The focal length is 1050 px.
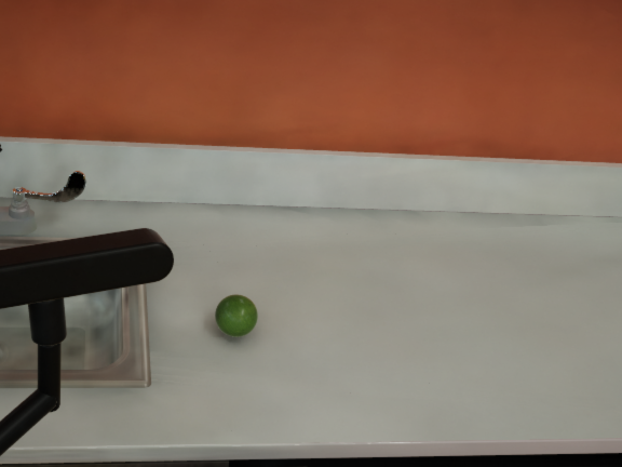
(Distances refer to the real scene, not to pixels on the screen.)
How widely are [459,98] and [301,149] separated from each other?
0.283 metres

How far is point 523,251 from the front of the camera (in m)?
1.801

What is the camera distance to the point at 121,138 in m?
1.732

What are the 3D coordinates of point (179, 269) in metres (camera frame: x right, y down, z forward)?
(-0.201, 0.056, 1.615)

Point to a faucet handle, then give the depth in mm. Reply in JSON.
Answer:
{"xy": [68, 191], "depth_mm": 1626}

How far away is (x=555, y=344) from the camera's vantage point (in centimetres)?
157.1

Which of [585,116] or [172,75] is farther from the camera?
[585,116]

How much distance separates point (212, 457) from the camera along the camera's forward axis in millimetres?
1296

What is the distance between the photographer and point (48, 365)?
72.7 centimetres

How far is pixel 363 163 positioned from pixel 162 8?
17.06 inches

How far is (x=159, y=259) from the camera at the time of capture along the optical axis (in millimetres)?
722

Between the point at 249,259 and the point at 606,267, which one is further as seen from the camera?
the point at 606,267

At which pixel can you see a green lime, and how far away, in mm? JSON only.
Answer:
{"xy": [242, 312], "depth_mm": 1449}

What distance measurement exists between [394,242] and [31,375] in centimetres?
67.3

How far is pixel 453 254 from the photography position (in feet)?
5.778

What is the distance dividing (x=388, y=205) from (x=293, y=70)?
12.16 inches

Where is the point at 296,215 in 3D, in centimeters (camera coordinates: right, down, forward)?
(-2.5, -3.1, 180.7)

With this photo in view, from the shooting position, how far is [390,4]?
5.536 feet

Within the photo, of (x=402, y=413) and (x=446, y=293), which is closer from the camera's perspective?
(x=402, y=413)
